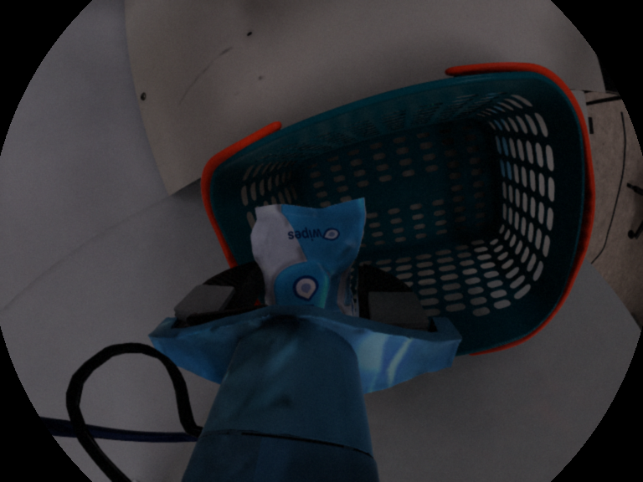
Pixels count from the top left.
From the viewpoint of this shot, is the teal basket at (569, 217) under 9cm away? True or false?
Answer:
False.
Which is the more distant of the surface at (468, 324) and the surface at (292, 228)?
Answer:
The surface at (468, 324).
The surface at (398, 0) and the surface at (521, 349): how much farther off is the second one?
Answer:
8.8cm.
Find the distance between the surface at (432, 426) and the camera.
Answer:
17.6cm.
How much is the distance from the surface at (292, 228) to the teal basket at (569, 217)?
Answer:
25.9cm.
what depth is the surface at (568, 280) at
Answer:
13.3cm.
